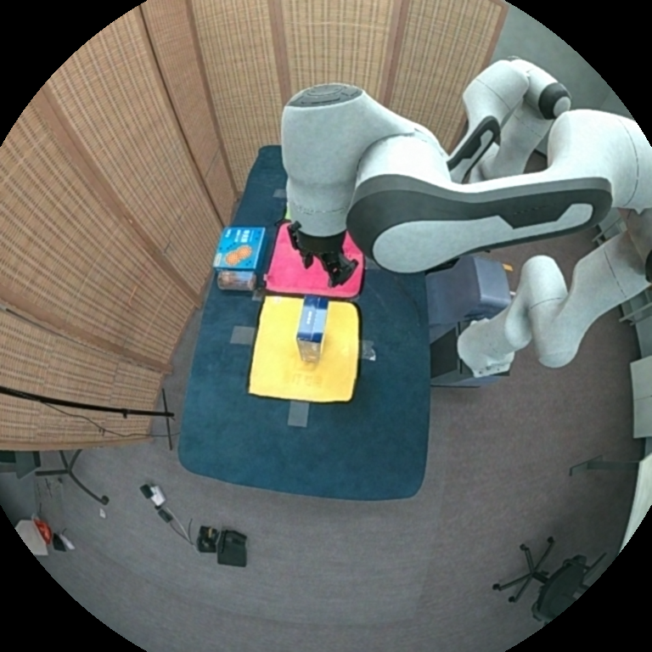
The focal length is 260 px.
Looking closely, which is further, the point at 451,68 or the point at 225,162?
the point at 225,162

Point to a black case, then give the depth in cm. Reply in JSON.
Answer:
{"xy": [231, 556], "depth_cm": 97.7}

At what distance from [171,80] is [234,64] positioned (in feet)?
1.417

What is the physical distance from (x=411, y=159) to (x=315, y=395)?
0.604 meters

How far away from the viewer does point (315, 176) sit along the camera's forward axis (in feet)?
0.725

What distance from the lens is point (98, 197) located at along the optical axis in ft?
1.824

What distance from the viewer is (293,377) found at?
68.6 centimetres

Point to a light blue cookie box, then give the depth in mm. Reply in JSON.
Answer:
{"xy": [243, 241], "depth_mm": 775}

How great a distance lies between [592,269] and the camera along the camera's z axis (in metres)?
0.262

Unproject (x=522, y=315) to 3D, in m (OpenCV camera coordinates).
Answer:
(0.465, -0.025, 0.482)

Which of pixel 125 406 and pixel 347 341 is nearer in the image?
pixel 347 341

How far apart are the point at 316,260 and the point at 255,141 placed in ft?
3.953

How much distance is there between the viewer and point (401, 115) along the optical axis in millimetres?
1024

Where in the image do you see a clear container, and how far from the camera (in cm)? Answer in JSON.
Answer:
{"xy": [247, 284], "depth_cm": 72.6}

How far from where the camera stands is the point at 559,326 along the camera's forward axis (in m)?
0.346

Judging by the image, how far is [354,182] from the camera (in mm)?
248

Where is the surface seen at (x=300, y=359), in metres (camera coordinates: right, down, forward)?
(-0.069, 0.093, 0.703)

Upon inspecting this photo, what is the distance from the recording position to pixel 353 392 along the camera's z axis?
67.6 cm

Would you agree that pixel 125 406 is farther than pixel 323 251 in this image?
Yes

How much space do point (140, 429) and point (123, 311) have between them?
707 millimetres
